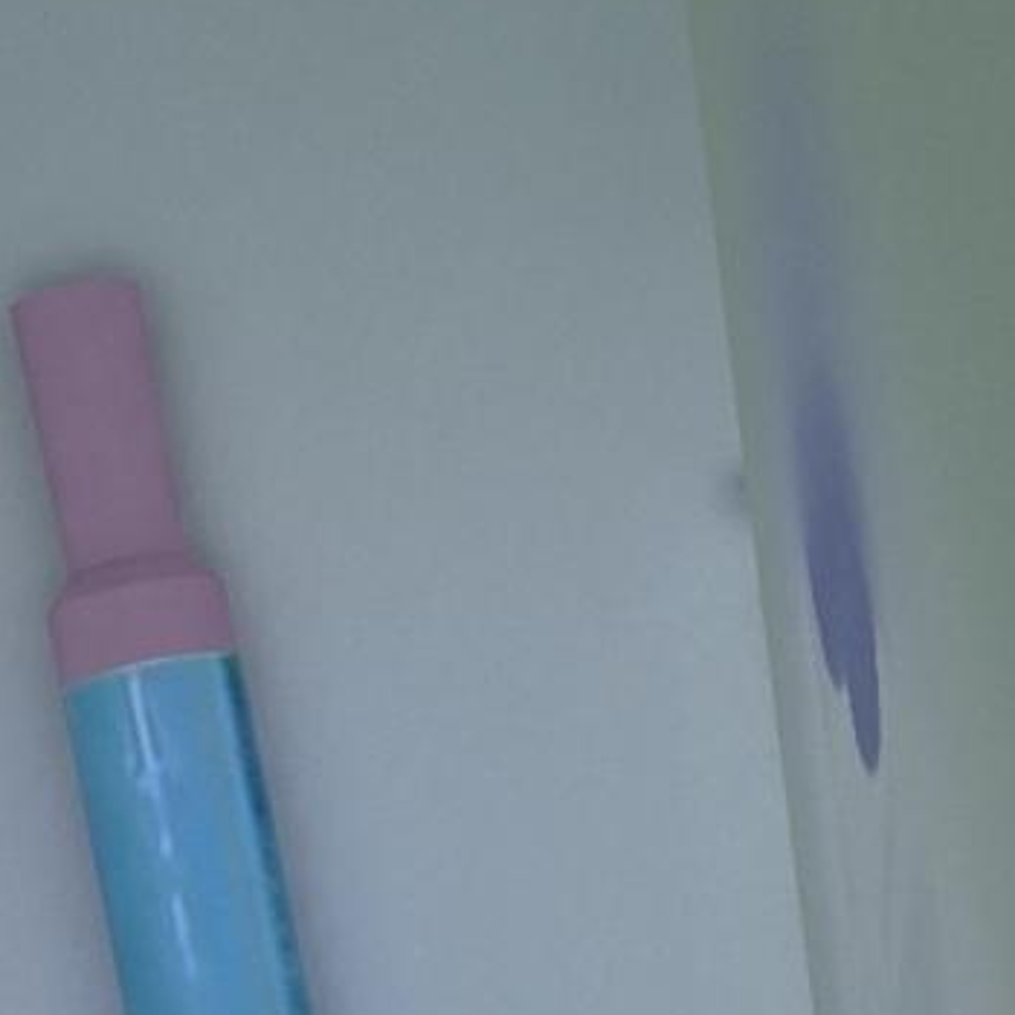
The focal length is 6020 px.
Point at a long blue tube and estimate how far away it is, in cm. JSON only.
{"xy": [149, 798], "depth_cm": 104.9}
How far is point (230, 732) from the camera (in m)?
1.06
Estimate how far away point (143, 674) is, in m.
1.05
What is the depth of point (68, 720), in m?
1.06
